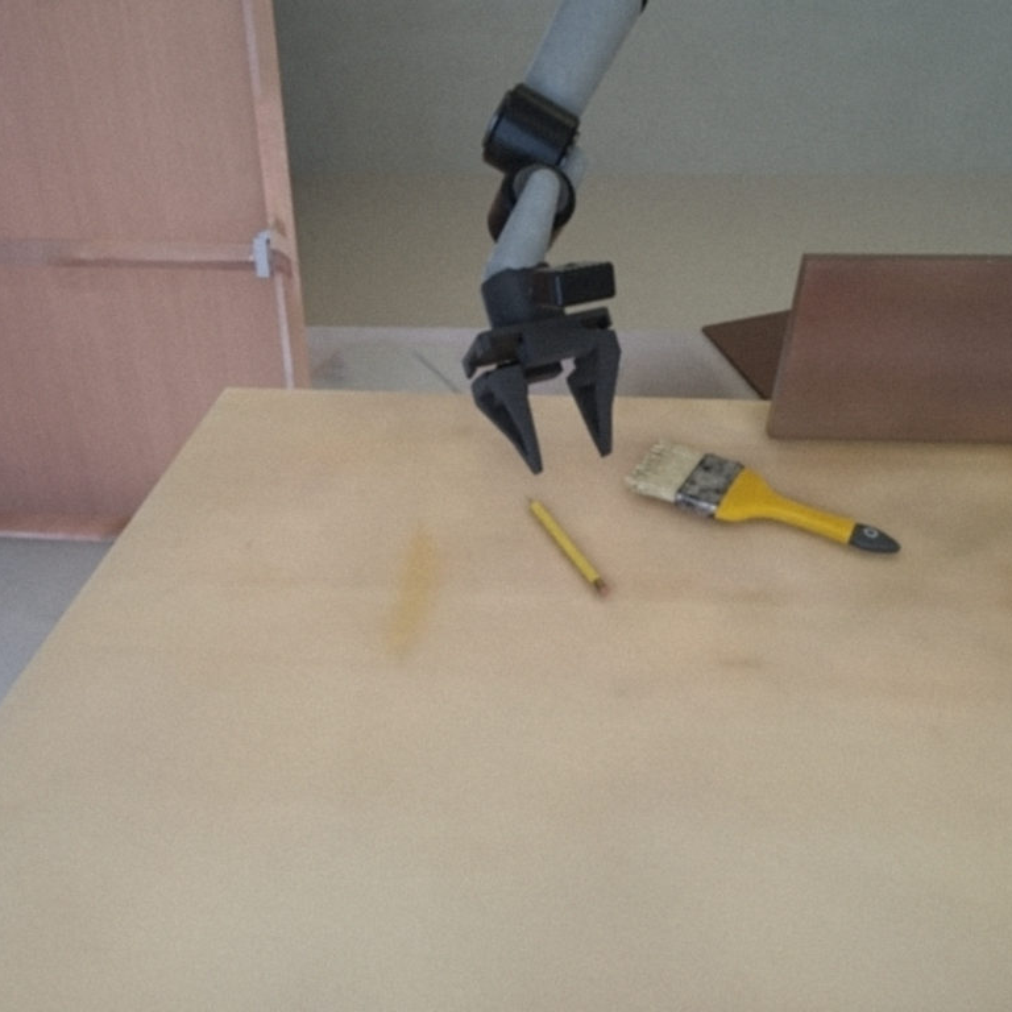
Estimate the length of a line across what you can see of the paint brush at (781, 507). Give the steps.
True size ≈ 21.1 cm
Edges: (639, 464), (897, 542)
Apparent size = sqrt((897 - 639)^2 + (542 - 464)^2) = 270 px
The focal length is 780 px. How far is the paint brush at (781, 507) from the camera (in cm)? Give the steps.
Distance = focal length * true size / apparent size = 780 * 21.1 / 270 = 61.0 cm
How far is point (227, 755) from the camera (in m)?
0.471
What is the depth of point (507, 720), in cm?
48.8
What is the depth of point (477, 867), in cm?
41.3
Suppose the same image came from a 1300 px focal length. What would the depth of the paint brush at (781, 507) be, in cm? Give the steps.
Distance = focal length * true size / apparent size = 1300 * 21.1 / 270 = 101.6 cm
